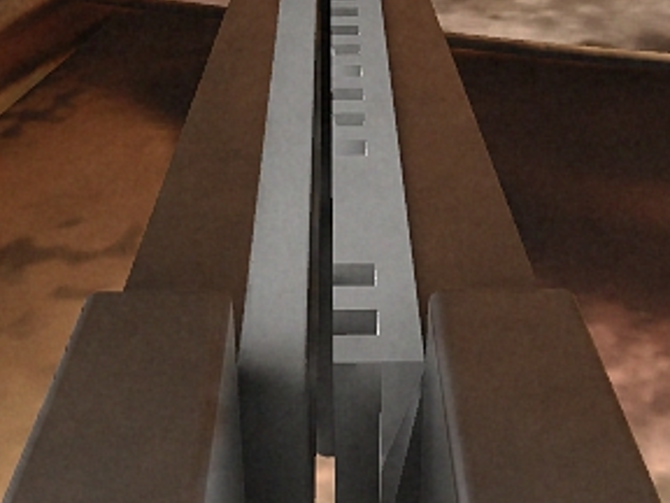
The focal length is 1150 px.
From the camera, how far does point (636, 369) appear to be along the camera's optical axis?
0.144 meters

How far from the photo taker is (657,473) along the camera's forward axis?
0.432 ft

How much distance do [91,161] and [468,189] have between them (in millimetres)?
150

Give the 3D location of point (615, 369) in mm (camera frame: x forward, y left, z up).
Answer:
(145, -35, -15)

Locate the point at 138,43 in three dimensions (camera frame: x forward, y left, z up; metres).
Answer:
(0.243, 0.041, 0.044)

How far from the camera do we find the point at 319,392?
4.13 inches

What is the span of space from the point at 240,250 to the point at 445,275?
0.033 ft

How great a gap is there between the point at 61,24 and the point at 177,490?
21.7 cm

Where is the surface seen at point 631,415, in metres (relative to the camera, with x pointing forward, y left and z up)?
(0.138, -0.036, -0.020)

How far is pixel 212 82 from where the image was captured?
0.245ft

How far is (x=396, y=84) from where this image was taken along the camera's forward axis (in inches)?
2.92

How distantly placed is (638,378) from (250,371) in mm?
104

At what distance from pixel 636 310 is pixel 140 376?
121 mm

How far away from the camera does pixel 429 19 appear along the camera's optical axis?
0.279 feet

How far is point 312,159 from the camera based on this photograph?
6.6 cm

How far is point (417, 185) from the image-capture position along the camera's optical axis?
6.2 cm

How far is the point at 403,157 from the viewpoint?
0.065m
